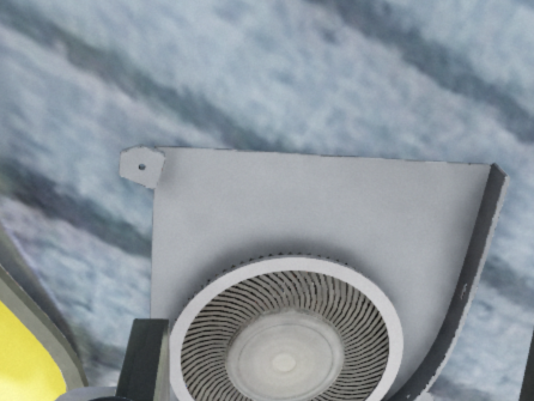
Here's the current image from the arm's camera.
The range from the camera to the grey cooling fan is 0.180 m.
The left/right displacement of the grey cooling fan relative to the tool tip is 0.005 m to the left.
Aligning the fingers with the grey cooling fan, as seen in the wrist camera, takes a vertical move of 0.004 m down.
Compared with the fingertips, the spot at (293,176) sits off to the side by 0.012 m to the left.
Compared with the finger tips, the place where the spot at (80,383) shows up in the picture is lower.
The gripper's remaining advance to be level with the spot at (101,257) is 0.011 m.
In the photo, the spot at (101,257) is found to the left of the gripper.
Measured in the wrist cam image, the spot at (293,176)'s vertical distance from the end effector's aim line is 0.038 m up.
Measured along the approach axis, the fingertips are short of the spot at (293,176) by 0.007 m.
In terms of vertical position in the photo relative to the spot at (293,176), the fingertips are further down.
